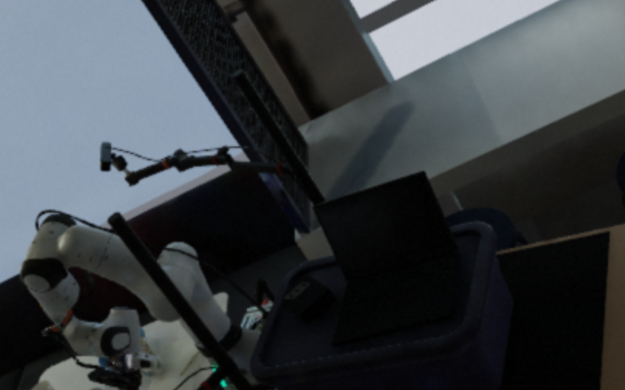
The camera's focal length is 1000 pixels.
**Question:** What's the distance from my viewpoint to the laptop at pixel <412, 292>?
**Answer:** I'd estimate 2.31 meters.

**Question:** What's the distance from my viewpoint to the spot at <312, 16>?
**Answer:** I'd estimate 3.58 meters.

**Question:** What's the distance from my viewpoint to the spot at <432, 93>?
**Answer:** I'd estimate 3.50 meters.

